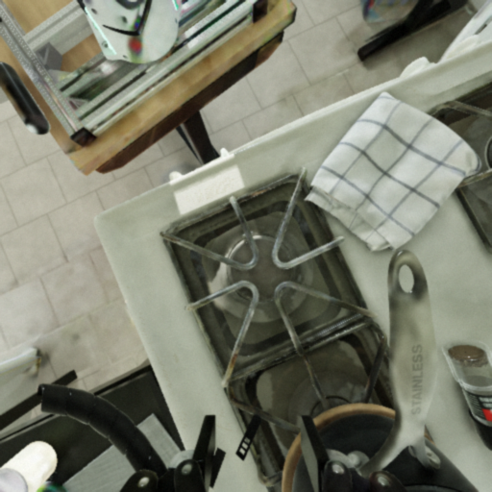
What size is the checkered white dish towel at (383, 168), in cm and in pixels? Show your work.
Real size ~ 14.2 cm
Edge pixels: (343, 137), (436, 211)
Size in pixels = sqrt((436 - 343)**2 + (211 - 137)**2) = 119 px
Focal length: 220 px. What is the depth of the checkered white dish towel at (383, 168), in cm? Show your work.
Depth = focal length * real size / size in pixels = 220 * 14.2 / 119 = 26.3 cm
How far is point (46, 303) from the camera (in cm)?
122.4
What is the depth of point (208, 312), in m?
0.304
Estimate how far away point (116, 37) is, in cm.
40.6
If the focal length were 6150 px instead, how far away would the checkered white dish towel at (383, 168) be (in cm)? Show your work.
Depth = focal length * real size / size in pixels = 6150 * 14.2 / 119 = 733.9 cm
